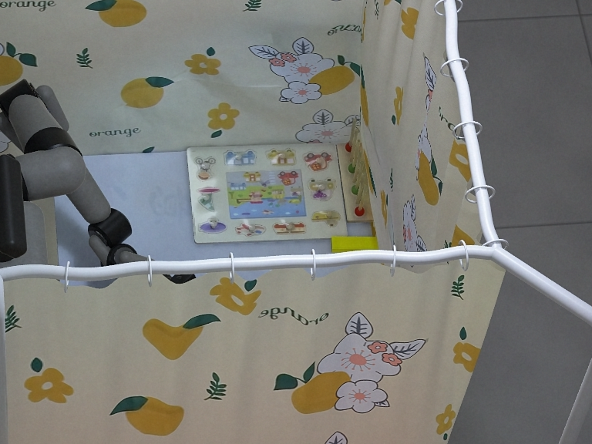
From the viewpoint of this photo, point [135, 253] is 4.3 metres away.
Point [587, 260] lies at a distance from point [157, 244] of about 1.3 metres.
Measured point to point, point [135, 253] and point [529, 424] are 1.2 metres apart.
The actual distance between point [479, 35] and point [549, 422] is close to 1.1 metres.
Of point [157, 244] and point [587, 260], the one with the larger depth is point [587, 260].
Point [92, 203] and point [549, 422] differ in depth, and the closer of them is point [92, 203].
